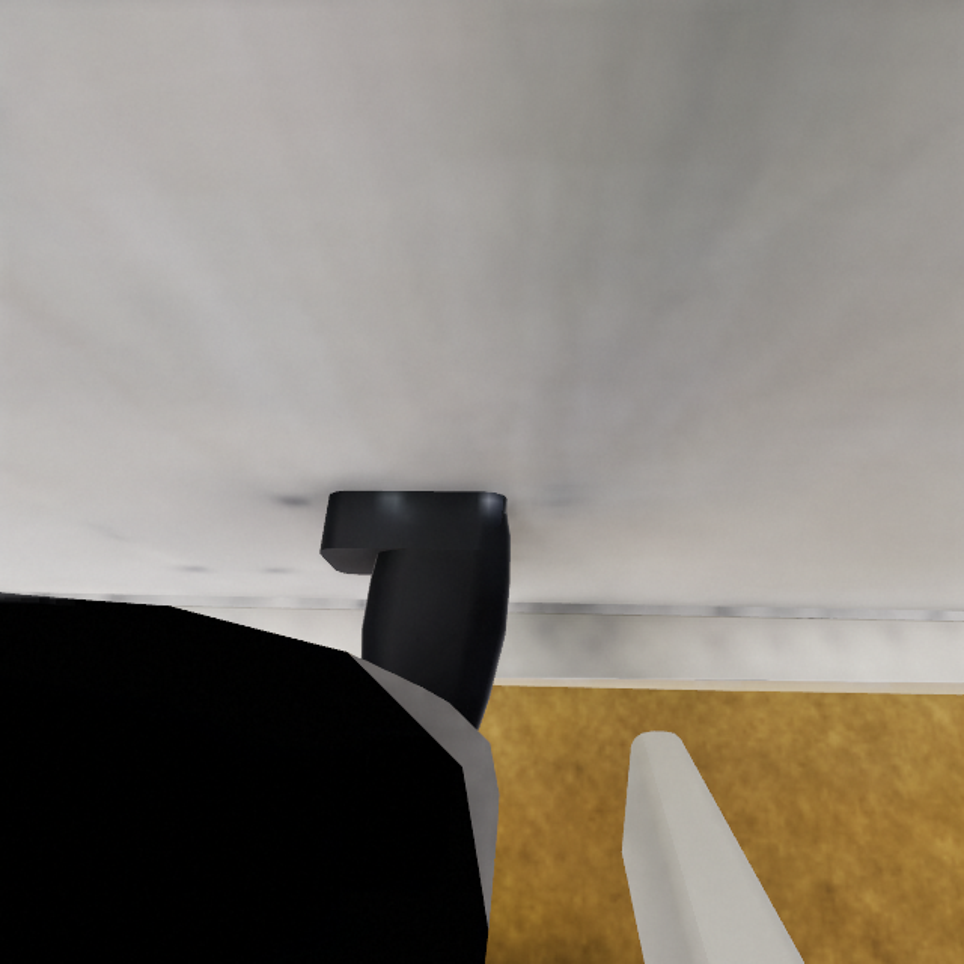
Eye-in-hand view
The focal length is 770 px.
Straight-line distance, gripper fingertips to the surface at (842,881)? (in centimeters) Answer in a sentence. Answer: From the end effector fingertips to the surface at (842,881) it is 44.6 cm.
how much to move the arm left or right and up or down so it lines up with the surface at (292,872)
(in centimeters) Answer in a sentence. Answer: To line the gripper up with the surface at (292,872), it should move 1.0 cm left and 2.0 cm down.
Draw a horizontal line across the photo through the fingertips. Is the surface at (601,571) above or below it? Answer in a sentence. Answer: In the photo, the surface at (601,571) is above the fingertips.
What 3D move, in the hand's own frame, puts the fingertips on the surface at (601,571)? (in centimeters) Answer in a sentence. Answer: The TCP reaches the surface at (601,571) after a tool-frame translation of 4.5 cm right, 2.5 cm down and 9.9 cm forward.
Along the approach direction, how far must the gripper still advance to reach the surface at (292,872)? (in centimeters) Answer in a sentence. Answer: Ignoring sideways offset, the surface at (292,872) is ahead of the fingertips along the gripper's axis by 0.7 cm.
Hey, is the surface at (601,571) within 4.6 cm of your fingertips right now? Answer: no
